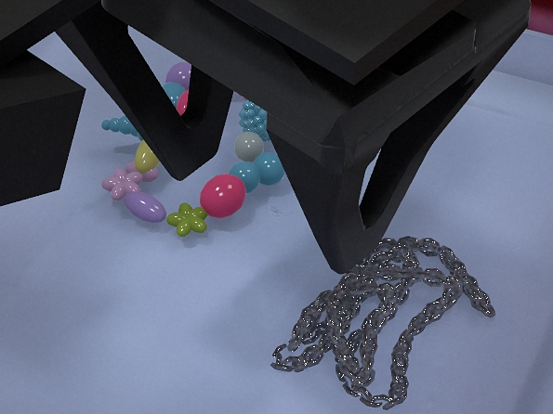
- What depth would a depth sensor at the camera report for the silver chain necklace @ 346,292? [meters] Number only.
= 0.513
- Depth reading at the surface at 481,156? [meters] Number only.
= 0.557
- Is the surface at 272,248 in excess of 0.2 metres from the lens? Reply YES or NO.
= YES
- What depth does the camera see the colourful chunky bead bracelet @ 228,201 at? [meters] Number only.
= 0.534
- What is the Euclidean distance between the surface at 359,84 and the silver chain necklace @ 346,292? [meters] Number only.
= 0.127
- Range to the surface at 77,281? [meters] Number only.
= 0.529
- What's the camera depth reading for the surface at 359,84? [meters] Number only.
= 0.395
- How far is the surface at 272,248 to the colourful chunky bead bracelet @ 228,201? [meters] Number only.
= 0.018
